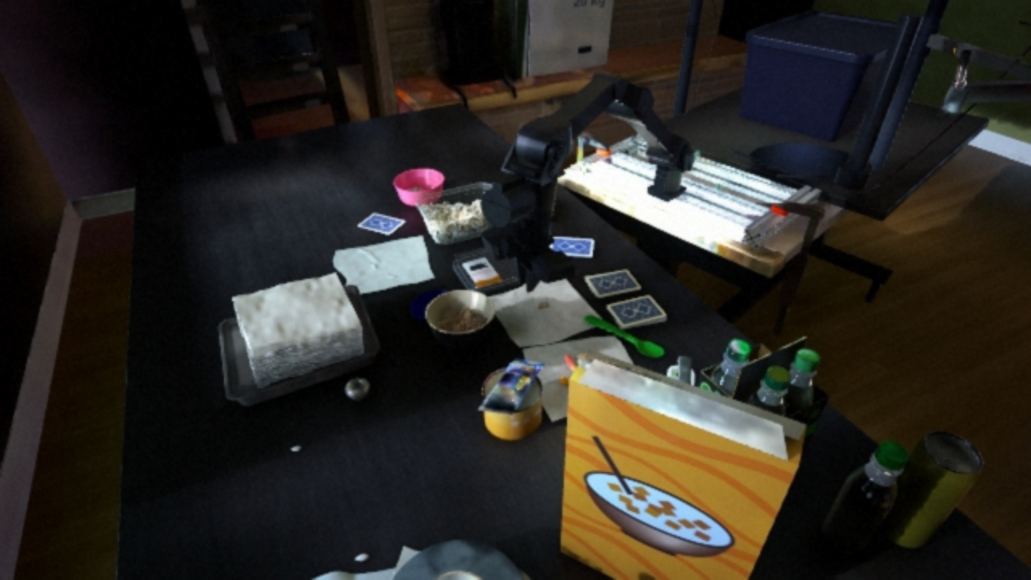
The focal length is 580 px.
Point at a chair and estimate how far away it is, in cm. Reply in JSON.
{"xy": [337, 97], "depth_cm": 216.1}
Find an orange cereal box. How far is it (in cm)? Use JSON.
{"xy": [645, 466], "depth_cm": 52.7}
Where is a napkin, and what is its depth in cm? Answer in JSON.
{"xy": [390, 263], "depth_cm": 117.0}
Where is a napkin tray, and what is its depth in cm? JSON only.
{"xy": [236, 381], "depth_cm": 88.2}
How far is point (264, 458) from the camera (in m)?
0.80
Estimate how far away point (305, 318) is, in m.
0.91
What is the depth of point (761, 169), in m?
1.44
